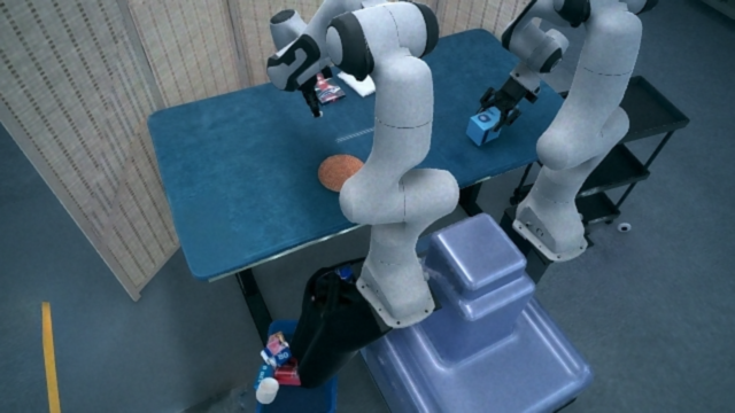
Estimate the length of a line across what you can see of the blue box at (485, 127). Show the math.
Real span: about 9.8 cm
Endpoints: (478, 114), (492, 139)
Span in the image = sqrt((492 - 478)^2 + (139 - 114)^2) = 29 px
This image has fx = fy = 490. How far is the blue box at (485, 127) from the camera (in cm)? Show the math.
Depth = focal length * real span / span in the image = 490 * 9.8 / 29 = 165.6 cm
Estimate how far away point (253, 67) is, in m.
2.161
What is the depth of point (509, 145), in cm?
163.3
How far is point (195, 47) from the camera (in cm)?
186.1
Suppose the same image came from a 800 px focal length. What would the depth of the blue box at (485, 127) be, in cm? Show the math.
Depth = focal length * real span / span in the image = 800 * 9.8 / 29 = 270.3 cm
